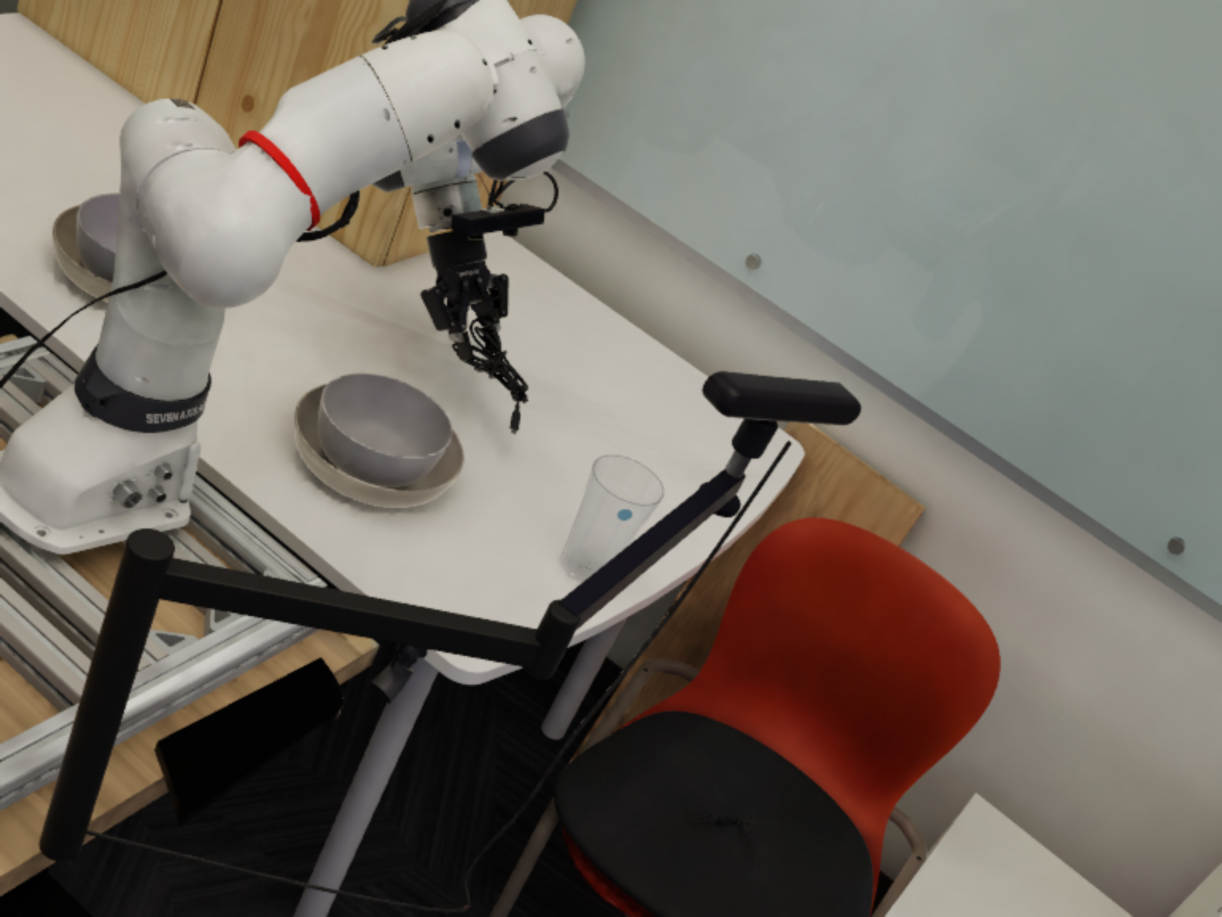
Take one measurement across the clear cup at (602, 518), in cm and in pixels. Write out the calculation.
True size ≈ 7.8 cm
Opposite edges: (577, 510), (638, 531)
Size in the image = √((638 − 577)² + (531 − 510)²) = 65 px
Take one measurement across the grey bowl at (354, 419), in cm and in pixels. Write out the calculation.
True size ≈ 15.8 cm
Opposite edges: (319, 406), (442, 455)
Size in the image = √((442 − 319)² + (455 − 406)²) = 132 px
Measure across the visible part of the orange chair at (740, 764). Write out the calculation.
True size ≈ 49.6 cm
Opposite edges: (629, 681), (906, 887)
Size in the image = √((906 − 629)² + (887 − 681)²) = 345 px
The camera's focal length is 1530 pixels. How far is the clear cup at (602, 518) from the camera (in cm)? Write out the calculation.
Depth = focal length × true size / size in the image = 1530 × 7.8 / 65 = 183.6 cm
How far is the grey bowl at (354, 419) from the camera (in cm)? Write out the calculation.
Depth = focal length × true size / size in the image = 1530 × 15.8 / 132 = 183.1 cm
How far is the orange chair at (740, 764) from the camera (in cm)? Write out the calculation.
Depth = focal length × true size / size in the image = 1530 × 49.6 / 345 = 220.0 cm
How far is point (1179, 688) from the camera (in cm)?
228.6
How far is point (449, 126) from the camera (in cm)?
143.7
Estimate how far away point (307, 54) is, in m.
2.259
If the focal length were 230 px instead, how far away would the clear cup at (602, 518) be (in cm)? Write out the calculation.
Depth = focal length × true size / size in the image = 230 × 7.8 / 65 = 27.6 cm
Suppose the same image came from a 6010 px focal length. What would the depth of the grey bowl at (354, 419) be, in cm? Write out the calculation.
Depth = focal length × true size / size in the image = 6010 × 15.8 / 132 = 719.4 cm
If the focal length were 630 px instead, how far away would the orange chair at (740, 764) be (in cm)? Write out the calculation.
Depth = focal length × true size / size in the image = 630 × 49.6 / 345 = 90.6 cm
